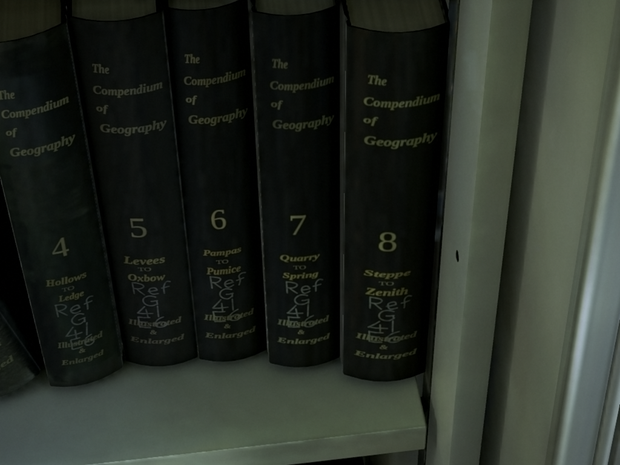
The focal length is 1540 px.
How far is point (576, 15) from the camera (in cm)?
67.4
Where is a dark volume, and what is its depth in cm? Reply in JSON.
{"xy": [217, 100], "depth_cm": 86.3}
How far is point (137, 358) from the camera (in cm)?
101.2
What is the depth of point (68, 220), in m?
0.903
